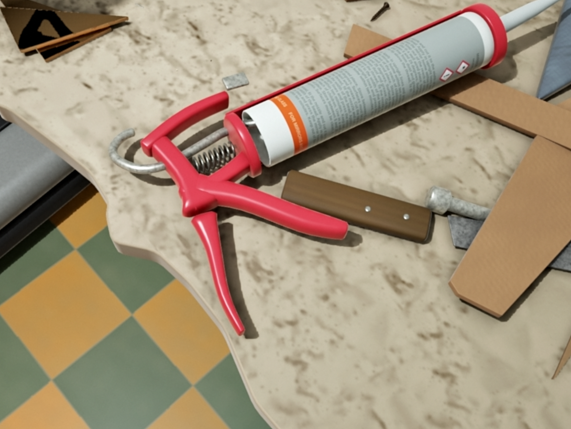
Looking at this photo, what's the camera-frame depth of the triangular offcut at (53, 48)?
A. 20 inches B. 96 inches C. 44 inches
A
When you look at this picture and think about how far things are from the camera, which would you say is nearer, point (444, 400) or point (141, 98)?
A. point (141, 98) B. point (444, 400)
B
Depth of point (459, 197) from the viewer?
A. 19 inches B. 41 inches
A
